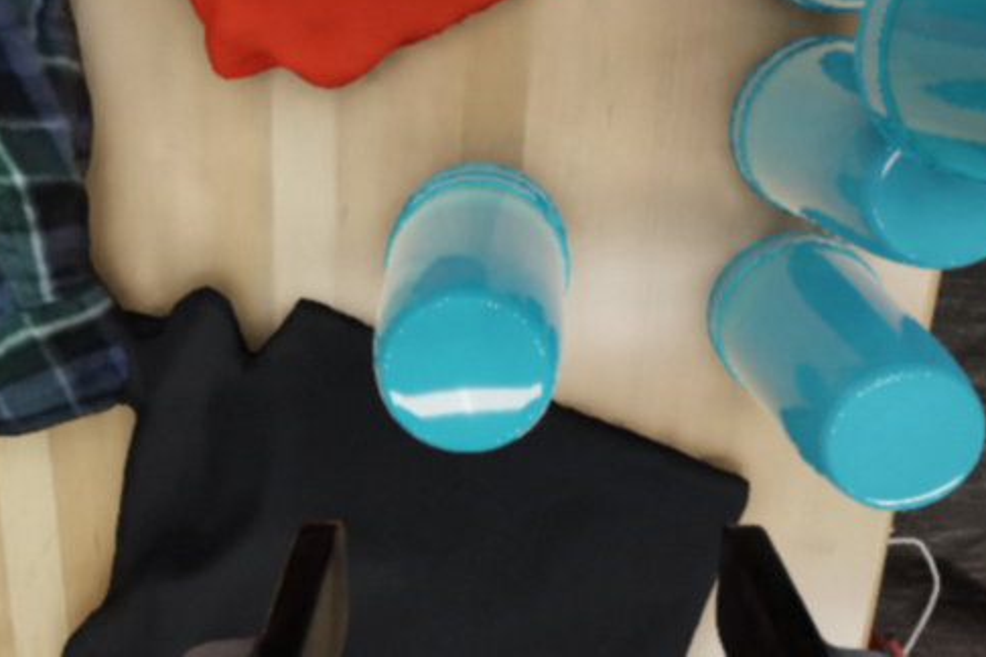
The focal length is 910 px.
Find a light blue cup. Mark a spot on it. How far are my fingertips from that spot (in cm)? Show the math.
Where the fingertips would meet: pixel (530, 545), depth ≈ 16.4 cm
Light blue cup: pixel (465, 286), depth ≈ 25.4 cm
Forward = object depth − fingertip depth = 25.4 − 16.4 = 9.0 cm
Right of the fingertips ≈ -1.5 cm
Down from the fingertips ≈ -4.3 cm
Straight-line distance = √(forward² + right² + down²) = √(9.0² + (-1.5)² + (-4.3)²) = 10.1 cm
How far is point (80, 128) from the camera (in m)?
0.360
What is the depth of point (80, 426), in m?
0.414
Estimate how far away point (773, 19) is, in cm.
36.1
